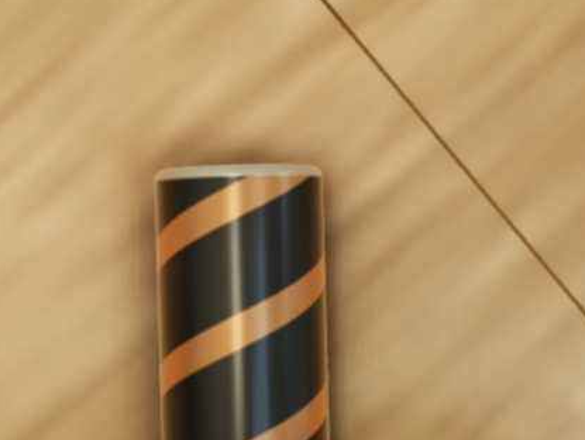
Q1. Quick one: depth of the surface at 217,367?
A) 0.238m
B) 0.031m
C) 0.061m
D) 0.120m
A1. D)

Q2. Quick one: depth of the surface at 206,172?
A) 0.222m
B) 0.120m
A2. B)

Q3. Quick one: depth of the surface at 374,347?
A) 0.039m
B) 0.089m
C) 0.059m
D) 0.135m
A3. D)

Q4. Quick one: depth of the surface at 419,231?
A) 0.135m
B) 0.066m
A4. A)

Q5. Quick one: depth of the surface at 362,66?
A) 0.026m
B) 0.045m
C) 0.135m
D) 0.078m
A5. C)

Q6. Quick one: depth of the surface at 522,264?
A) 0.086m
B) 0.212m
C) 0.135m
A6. C)

